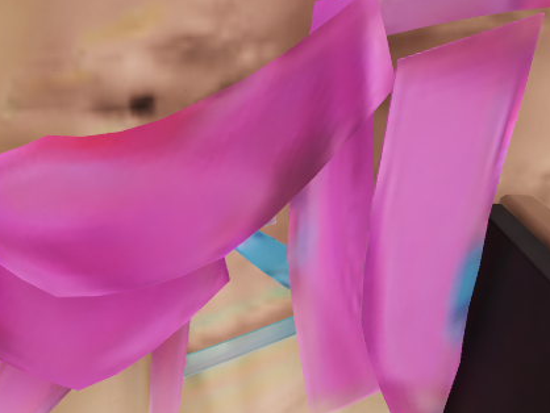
Work out how far the spot at pixel (320,328) is from the camera's viewpoint. Say it as you would aloud.
Answer: Ninety-two millimetres.
how far the pink fringe at (82,237) from the spot at pixel (320,328)
Say it as you would aloud.
Answer: Thirty-four millimetres.
The pink fringe at (82,237) is how far from the camera? Say it as you would aloud.
Answer: Sixty-nine millimetres.
How far from the camera would you say the spot at pixel (498,137) is? Say it as you would aloud.
Answer: Seventy millimetres.
